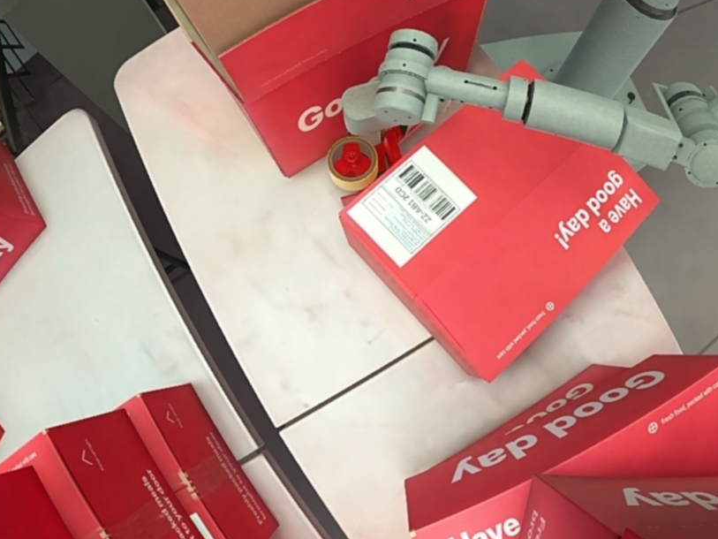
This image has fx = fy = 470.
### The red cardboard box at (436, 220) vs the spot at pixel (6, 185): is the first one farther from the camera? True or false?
false

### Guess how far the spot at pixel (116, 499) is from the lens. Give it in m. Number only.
0.476

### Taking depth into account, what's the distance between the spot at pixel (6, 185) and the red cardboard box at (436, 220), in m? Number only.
0.912

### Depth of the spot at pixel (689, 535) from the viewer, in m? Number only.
0.199

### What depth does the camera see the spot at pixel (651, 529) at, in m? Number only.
0.215

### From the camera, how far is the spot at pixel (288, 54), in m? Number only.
0.500

